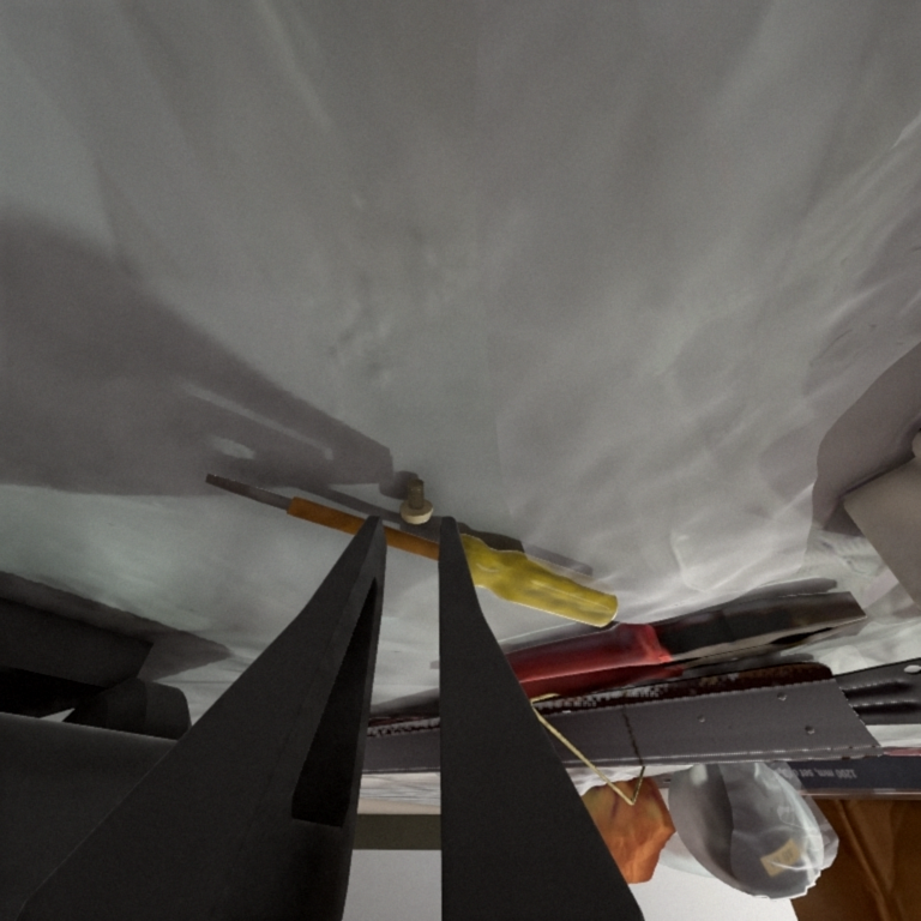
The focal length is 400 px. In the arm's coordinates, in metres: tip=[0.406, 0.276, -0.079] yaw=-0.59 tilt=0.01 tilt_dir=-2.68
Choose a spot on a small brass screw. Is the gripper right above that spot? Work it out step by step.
Small brass screw: at (416, 505)
Where the gripper would land: (417, 490)
Error right in the picture: about 0.000 m
Error up in the picture: about -0.005 m
Picture right, in the arm's axes = (cos(yaw), sin(yaw)) = (cos(-0.59), sin(-0.59)) = (0.831, -0.556)
Picture up, in the arm's axes = (-sin(yaw), cos(yaw)) = (0.556, 0.831)
Move = error right * picture right + error up * picture up = 0.000 * (0.831, -0.556) + (-0.005) * (0.556, 0.831) = (-0.003, -0.004) m
Target = tip + move = (0.406, 0.276) + (-0.003, -0.004) = (0.403, 0.272) m
Length of the move = sqrt((-0.003)^2 + (-0.004)^2) = 0.005 m
Lined up (within 0.02 m)? 0.005 < 0.02, so yes
